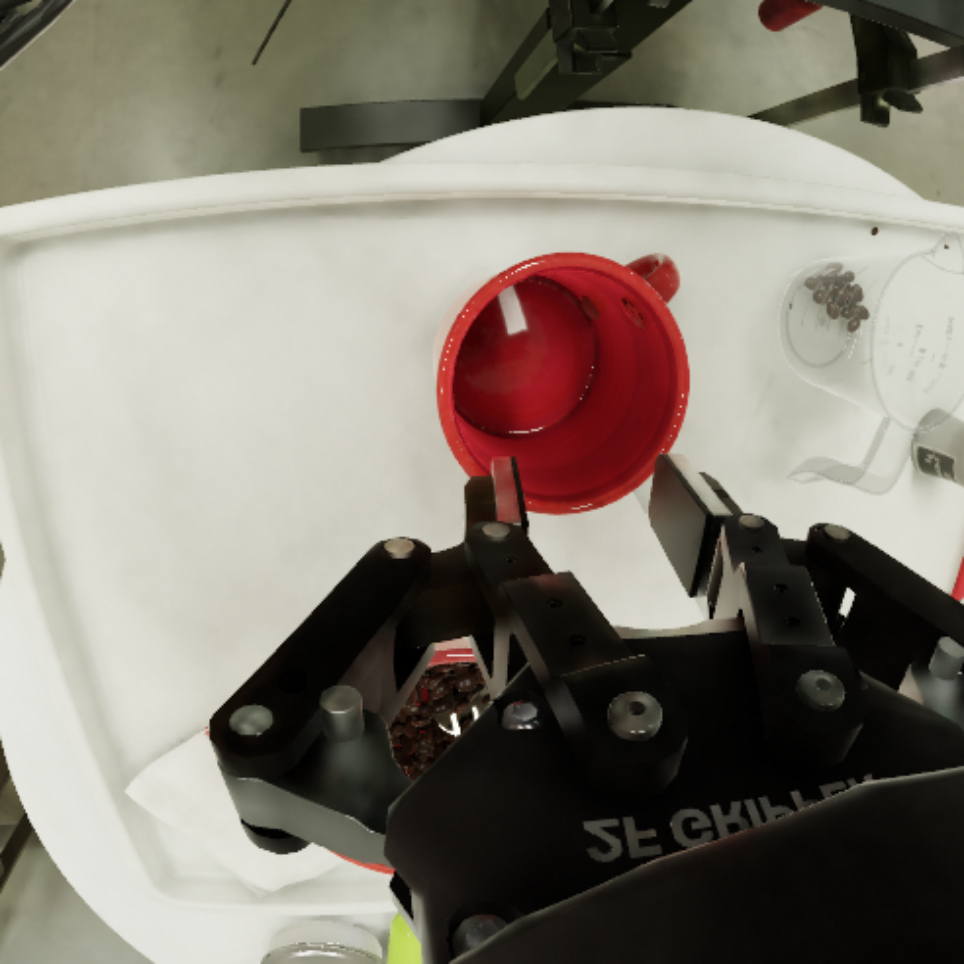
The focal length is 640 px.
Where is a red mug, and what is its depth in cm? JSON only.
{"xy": [578, 394], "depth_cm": 29.5}
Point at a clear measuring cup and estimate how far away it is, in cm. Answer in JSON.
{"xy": [855, 316], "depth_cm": 22.9}
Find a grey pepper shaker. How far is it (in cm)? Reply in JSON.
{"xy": [953, 451], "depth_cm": 29.4}
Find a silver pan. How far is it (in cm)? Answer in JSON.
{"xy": [349, 935], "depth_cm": 36.9}
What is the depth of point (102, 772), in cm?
29.7
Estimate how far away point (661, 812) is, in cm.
6.1
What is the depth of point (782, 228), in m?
0.288
